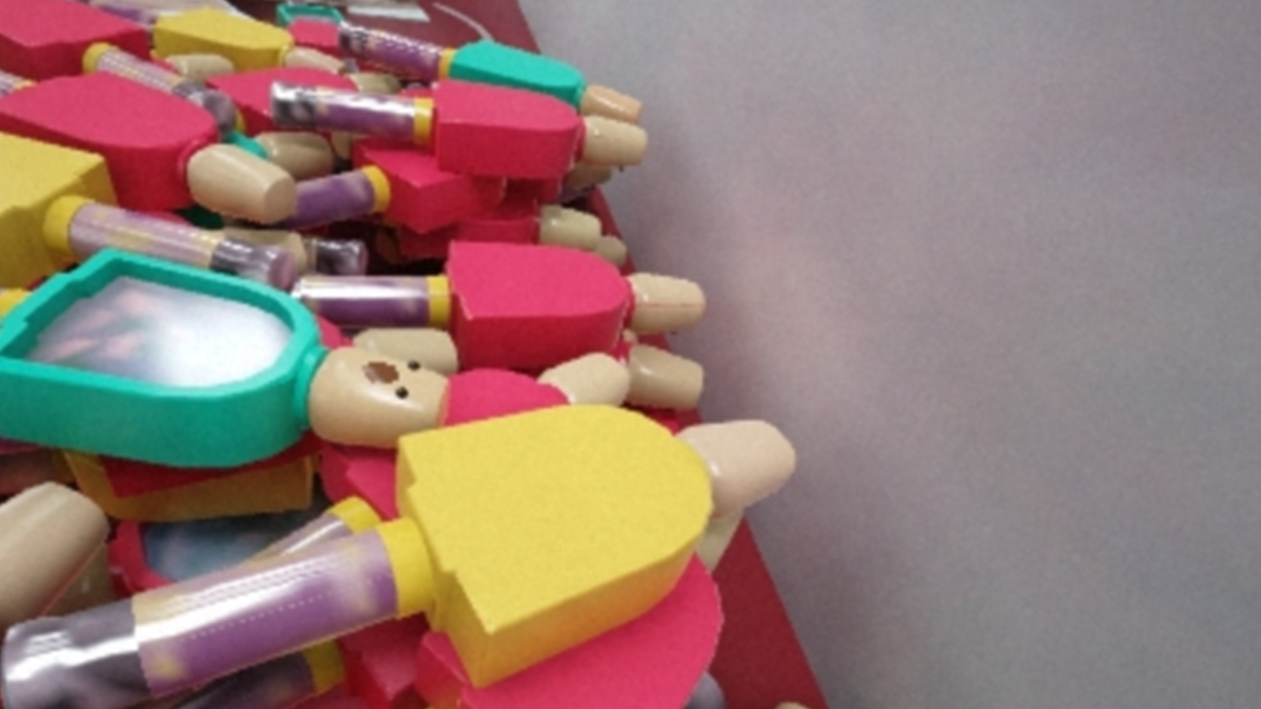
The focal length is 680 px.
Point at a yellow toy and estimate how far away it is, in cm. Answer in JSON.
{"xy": [523, 529], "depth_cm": 15.4}
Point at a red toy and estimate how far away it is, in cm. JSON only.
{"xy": [173, 154], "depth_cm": 25.7}
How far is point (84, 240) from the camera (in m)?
0.22
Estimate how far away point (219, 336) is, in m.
0.19
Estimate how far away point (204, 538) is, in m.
0.23
